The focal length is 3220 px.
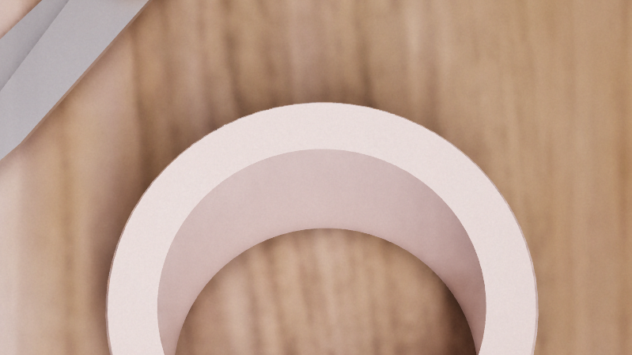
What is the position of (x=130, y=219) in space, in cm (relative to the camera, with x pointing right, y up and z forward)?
(-3.4, -0.8, 59.3)

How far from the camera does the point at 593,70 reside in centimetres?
65.5

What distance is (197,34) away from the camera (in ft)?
2.16

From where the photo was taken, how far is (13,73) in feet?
2.13

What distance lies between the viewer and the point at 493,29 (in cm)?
65.8

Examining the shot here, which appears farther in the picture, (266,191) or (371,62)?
(371,62)

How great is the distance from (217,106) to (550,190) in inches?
2.74

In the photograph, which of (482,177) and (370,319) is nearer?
(482,177)

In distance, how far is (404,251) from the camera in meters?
0.64

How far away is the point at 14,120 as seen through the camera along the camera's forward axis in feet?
2.12

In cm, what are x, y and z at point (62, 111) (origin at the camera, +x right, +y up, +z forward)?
(-5.1, 1.3, 65.4)

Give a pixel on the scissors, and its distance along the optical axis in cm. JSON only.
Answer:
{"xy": [16, 65], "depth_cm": 65.3}

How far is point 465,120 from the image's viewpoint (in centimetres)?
65.2

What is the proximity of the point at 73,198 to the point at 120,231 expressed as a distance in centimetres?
1.2

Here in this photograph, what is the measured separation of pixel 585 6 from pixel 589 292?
0.199 feet

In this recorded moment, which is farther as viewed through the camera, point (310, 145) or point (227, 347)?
point (227, 347)

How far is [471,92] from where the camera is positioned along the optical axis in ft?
2.15

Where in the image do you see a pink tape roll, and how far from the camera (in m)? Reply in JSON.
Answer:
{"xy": [290, 159], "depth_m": 0.601}

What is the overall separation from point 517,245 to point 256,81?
0.287 ft
